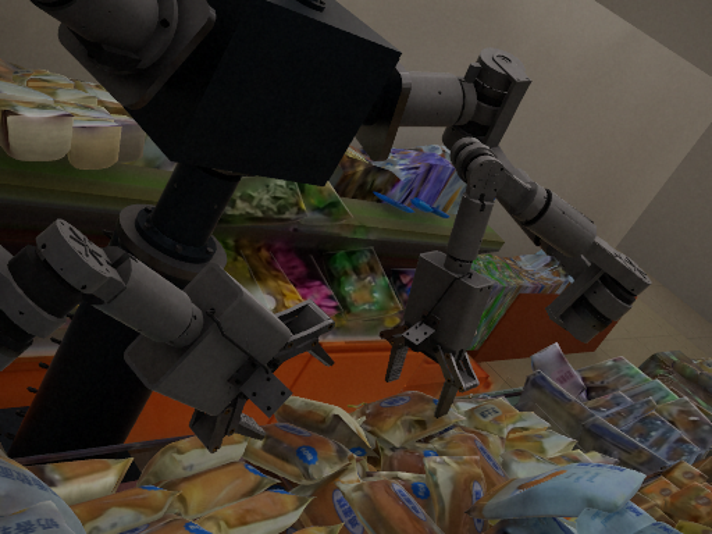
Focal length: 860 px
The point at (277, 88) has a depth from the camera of 1.031 m.
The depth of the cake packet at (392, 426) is 1.117 m.
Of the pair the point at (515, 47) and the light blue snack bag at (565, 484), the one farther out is the point at (515, 47).
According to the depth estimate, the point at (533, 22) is 2.708 m from the camera.
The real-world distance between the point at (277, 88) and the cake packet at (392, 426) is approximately 0.455 m.
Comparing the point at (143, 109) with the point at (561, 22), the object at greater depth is the point at (561, 22).
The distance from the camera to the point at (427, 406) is 1.171 m.
